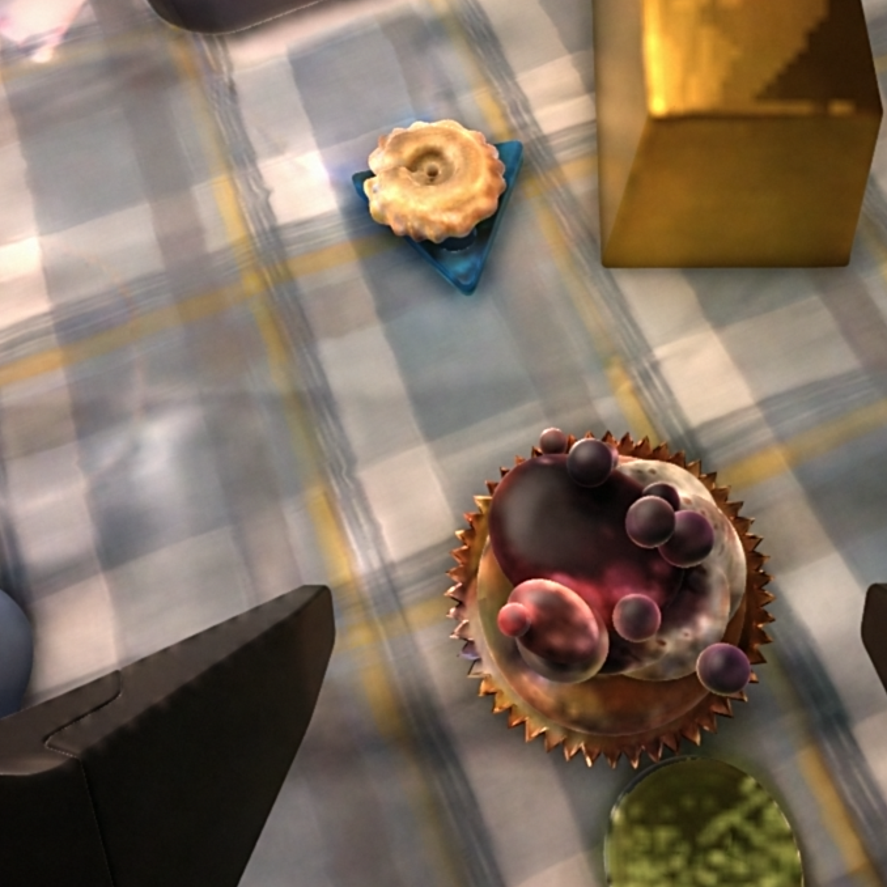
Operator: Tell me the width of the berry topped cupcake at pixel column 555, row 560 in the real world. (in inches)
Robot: Approx. 2.6 in
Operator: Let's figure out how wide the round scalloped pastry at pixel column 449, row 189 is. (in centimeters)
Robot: Approx. 4.0 cm
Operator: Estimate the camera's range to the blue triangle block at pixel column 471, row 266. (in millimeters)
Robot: Approx. 191 mm
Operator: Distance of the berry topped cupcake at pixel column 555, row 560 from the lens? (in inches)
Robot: Approx. 4.4 in
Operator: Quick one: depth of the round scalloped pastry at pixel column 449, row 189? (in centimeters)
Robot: Approx. 18.6 cm
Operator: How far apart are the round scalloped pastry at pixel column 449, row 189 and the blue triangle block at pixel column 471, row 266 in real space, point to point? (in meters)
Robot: Approx. 0.022 m
